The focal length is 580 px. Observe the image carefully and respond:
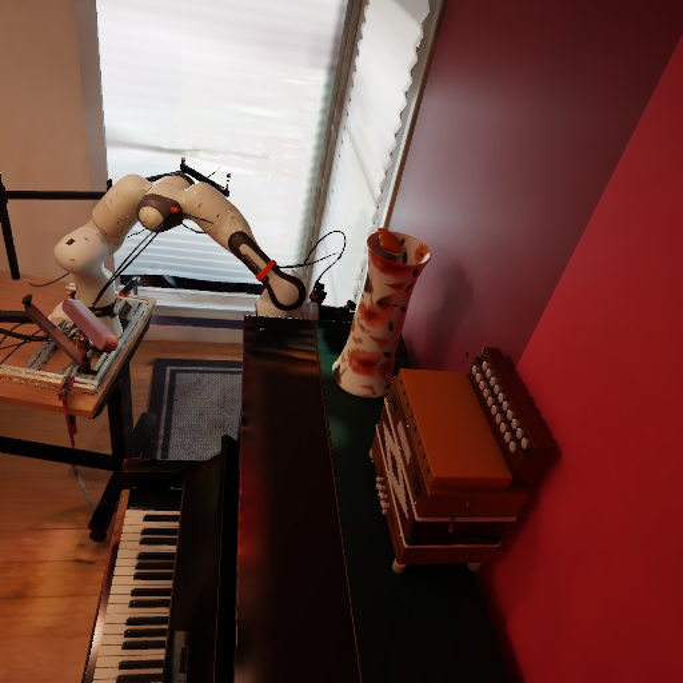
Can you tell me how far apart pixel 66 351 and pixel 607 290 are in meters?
1.095

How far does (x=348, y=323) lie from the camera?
4.740 ft

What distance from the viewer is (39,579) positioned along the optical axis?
2091mm

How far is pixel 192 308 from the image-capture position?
10.222 ft

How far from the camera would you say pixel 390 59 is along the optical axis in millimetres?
1821

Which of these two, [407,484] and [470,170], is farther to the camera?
[470,170]

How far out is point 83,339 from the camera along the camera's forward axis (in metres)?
1.207

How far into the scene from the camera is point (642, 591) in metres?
0.652

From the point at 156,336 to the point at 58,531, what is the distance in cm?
122.0

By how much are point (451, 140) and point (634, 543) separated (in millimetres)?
933

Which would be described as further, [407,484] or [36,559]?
[36,559]

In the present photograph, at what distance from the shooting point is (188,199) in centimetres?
151.4

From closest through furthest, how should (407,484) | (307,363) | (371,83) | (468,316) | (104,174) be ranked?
(407,484) < (468,316) < (307,363) < (371,83) < (104,174)

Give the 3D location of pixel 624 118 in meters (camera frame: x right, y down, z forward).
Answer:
(0.360, -0.284, 0.730)

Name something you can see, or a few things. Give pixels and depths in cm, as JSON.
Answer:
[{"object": "brown button accordion", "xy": [435, 498], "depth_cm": 82.1}, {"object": "piano", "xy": [311, 607], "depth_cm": 86.7}]

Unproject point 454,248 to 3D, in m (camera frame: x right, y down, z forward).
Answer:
(0.243, -0.200, 1.240)

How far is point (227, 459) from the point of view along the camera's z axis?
1.461 m

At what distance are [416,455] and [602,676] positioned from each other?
356mm
